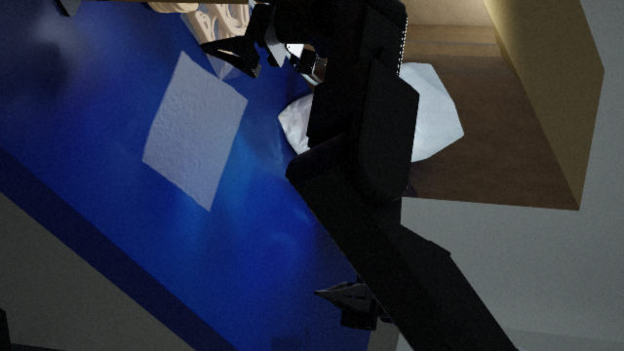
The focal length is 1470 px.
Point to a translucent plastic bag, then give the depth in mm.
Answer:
(183, 142), 2098 mm

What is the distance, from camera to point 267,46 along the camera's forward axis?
1.820 metres

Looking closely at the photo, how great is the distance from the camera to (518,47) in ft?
7.673

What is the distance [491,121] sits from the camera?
2.525 metres

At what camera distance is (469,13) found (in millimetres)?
2197

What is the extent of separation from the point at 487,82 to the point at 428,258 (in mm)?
823

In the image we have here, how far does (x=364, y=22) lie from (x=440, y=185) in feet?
3.800

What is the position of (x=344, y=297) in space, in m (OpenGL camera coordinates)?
(0.052, -0.196, -2.360)

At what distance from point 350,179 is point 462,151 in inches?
44.22

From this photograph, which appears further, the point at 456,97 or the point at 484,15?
the point at 456,97

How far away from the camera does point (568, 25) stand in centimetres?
262.0

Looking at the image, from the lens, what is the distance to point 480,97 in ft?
8.049

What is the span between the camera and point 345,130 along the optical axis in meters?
1.635

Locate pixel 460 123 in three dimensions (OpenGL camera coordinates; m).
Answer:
(0.259, 0.091, -2.562)

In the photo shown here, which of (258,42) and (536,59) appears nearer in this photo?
(258,42)

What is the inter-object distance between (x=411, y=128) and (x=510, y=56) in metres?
0.698

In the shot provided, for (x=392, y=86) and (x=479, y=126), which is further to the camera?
(x=479, y=126)

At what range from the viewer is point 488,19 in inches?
86.71
